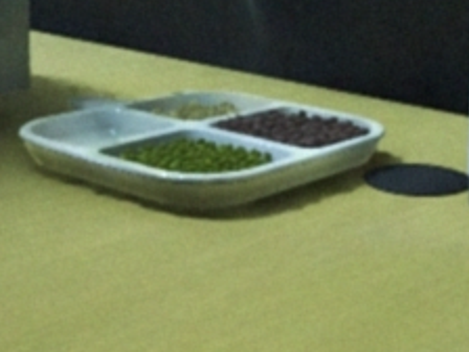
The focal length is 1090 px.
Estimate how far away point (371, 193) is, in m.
0.572
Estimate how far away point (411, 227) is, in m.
0.520
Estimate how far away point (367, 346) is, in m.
0.389
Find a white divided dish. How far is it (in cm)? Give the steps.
Location: (128, 122)
Endpoints: (27, 148), (376, 148)
Apparent size = 376 - 27 = 349 px
Actual size ≈ 18.7 cm
Depth = focal length × actual size / apparent size = 1090 × 18.7 / 349 = 58.4 cm
